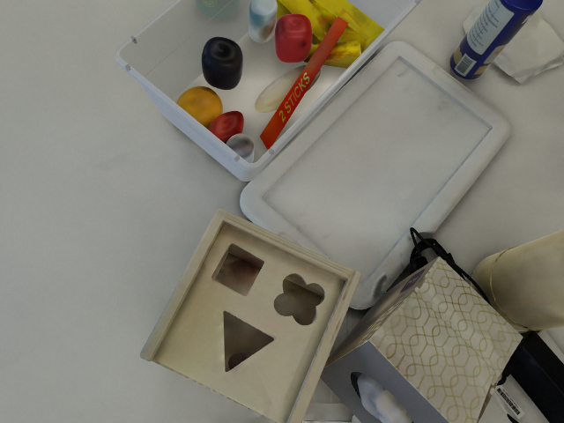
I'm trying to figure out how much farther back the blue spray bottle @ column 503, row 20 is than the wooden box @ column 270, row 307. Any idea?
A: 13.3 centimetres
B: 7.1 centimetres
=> A: 13.3 centimetres
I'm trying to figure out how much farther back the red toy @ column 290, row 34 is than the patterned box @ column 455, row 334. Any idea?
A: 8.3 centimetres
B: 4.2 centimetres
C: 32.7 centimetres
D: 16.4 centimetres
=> D: 16.4 centimetres
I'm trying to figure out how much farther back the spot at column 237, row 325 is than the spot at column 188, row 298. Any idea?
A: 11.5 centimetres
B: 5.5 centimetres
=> A: 11.5 centimetres
